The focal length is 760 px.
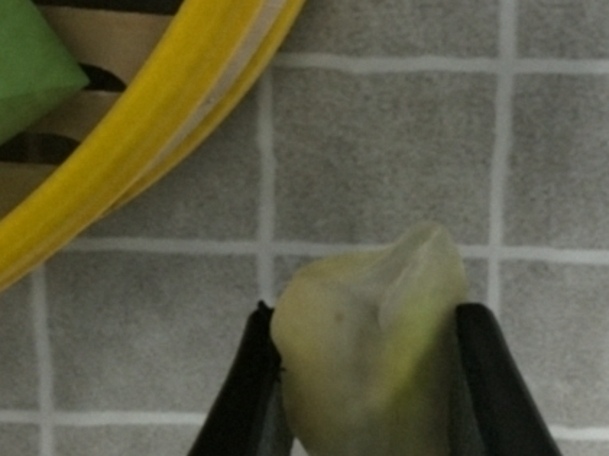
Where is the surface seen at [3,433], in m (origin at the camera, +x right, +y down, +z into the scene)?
(-0.064, 0.044, 0.176)

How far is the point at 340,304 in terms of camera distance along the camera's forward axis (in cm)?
9.8

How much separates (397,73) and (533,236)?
0.043 meters

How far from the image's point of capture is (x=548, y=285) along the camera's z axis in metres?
0.154

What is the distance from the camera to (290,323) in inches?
4.16

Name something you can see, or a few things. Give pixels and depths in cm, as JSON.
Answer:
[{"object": "pale yellow green dumpling", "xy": [382, 332], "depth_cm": 9.9}]

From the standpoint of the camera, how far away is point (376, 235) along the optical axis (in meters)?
0.156

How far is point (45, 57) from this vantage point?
117 mm

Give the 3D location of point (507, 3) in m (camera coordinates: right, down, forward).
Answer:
(0.039, -0.043, 0.140)

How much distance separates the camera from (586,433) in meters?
0.161

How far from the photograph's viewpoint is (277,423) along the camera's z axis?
0.112m

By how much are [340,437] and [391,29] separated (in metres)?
0.078

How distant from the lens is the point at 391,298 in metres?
0.096

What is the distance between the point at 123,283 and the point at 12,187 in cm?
3.7
